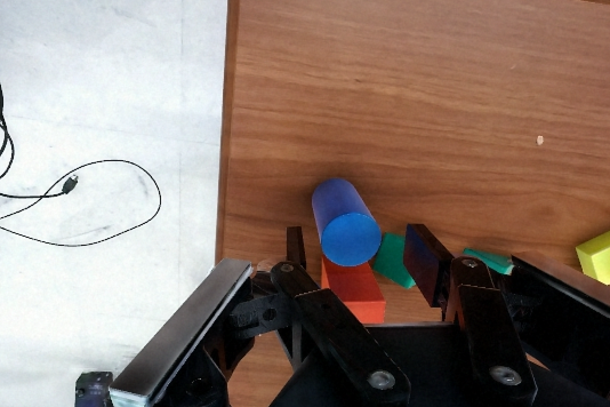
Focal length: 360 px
The real-world width of the blue cylinder at (x=336, y=204) is close to 2.8 centimeters.
Of the long yellow block at (x=609, y=255) and the blue cylinder at (x=336, y=204), the camera is closer to the blue cylinder.
distance from the long yellow block at (x=609, y=255) to the blue cylinder at (x=336, y=204) is roughly 19.4 centimeters
